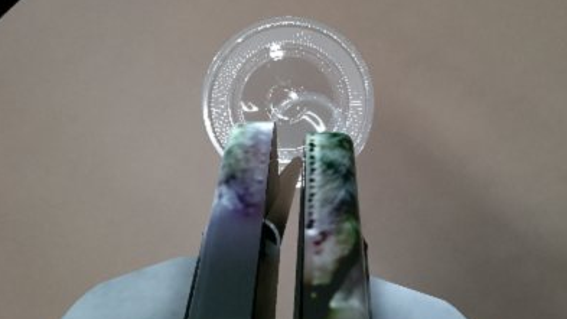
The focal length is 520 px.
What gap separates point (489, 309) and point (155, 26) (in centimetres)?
37.1

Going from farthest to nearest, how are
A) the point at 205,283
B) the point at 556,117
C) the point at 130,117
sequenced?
the point at 130,117, the point at 556,117, the point at 205,283

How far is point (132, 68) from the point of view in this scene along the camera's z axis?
1.530ft

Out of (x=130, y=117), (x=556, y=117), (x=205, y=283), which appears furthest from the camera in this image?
(x=130, y=117)

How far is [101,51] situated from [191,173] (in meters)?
0.136

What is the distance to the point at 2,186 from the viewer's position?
474 millimetres

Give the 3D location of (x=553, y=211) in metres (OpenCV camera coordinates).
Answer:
(0.220, 0.042, 0.414)

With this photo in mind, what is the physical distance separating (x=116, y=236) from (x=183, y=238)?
2.33 inches

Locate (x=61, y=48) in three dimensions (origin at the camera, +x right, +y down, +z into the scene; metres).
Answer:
(-0.197, -0.099, 0.476)

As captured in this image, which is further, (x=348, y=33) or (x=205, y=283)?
(x=348, y=33)

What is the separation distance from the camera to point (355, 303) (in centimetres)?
4.9

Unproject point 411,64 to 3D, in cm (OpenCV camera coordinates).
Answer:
(10.9, -8.1, 43.6)

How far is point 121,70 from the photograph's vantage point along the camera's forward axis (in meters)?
0.467

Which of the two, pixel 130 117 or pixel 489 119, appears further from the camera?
pixel 130 117

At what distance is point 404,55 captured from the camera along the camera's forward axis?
43.7 centimetres

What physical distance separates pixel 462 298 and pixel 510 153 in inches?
4.92

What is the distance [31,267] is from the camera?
0.466 metres

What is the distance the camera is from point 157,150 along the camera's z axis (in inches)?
18.05

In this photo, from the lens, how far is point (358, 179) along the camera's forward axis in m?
0.435

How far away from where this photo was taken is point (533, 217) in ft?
1.364

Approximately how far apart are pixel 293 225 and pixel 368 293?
1.274 feet

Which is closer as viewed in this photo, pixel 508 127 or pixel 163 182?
pixel 508 127

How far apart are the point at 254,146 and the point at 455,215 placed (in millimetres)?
385
